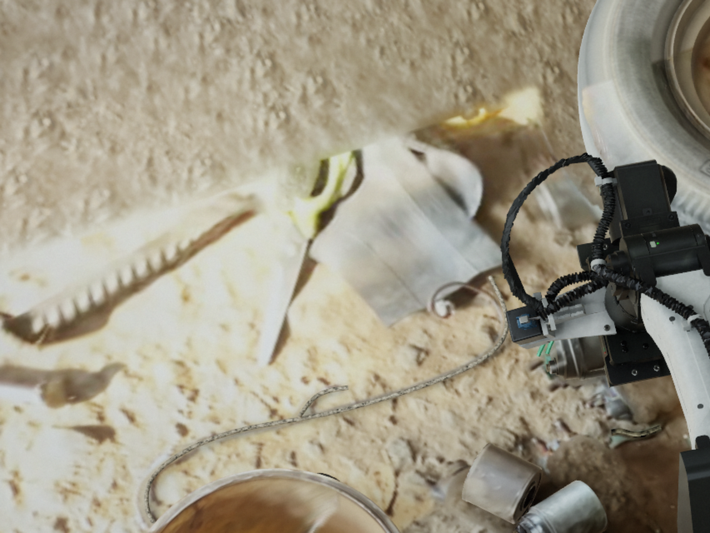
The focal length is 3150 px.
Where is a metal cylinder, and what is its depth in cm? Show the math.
Pixel: (498, 479)
Opposite edges: (488, 511), (516, 455)
Apparent size = √((516 - 488)² + (511 - 455)²) = 63 px
Actual size ≈ 5.6 cm
Distance from the camera = focal length · actual size / apparent size = 3150 · 5.6 / 63 = 280.0 cm
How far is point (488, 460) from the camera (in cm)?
281.5
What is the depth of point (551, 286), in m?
2.77
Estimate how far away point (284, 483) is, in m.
2.63
